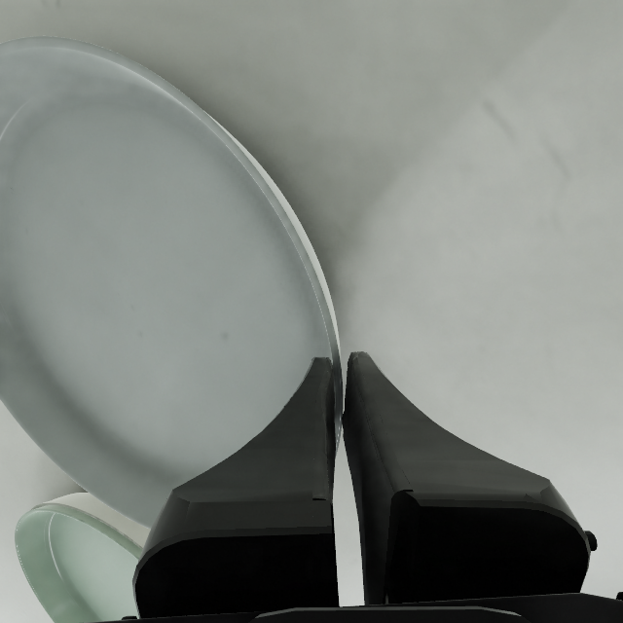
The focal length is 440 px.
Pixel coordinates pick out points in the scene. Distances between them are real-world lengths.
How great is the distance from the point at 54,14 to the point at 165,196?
3.56 inches

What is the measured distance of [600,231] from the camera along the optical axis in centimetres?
11.5

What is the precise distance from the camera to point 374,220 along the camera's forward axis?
0.460 ft

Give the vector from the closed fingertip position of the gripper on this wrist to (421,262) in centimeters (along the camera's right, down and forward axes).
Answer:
(2.8, -3.9, 2.0)

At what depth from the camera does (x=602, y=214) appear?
0.11 metres

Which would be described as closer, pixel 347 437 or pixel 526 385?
pixel 347 437

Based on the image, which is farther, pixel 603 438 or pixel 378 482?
pixel 603 438

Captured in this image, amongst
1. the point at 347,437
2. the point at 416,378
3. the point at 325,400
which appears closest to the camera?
the point at 325,400

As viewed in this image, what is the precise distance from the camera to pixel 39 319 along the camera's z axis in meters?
0.20

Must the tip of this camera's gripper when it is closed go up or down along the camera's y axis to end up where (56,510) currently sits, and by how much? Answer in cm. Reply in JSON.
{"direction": "down", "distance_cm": 9.4}

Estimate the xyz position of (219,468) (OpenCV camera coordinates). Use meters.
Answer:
(-0.013, 0.022, 0.062)

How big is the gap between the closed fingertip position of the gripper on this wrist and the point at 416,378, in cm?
4.7

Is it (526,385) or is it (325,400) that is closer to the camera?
(325,400)

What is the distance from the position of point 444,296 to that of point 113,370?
0.14 m

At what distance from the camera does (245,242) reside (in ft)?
0.44

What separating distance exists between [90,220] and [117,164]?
27 millimetres

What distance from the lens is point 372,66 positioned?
0.406 feet

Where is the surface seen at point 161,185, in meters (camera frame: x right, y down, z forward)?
(-0.048, -0.040, 0.140)

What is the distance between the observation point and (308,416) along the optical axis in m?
0.08

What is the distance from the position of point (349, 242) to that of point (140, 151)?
0.07m

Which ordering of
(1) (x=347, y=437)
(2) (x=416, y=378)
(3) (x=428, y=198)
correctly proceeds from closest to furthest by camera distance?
(1) (x=347, y=437)
(3) (x=428, y=198)
(2) (x=416, y=378)

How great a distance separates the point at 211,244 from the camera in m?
0.14

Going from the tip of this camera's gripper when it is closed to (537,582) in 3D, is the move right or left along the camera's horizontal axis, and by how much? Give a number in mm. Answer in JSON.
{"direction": "right", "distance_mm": 19}

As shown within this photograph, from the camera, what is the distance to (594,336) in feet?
0.41

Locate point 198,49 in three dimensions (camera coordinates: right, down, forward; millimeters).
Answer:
(-37, -86, 144)

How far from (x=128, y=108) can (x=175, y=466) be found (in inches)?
5.80

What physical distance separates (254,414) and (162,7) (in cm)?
14.2
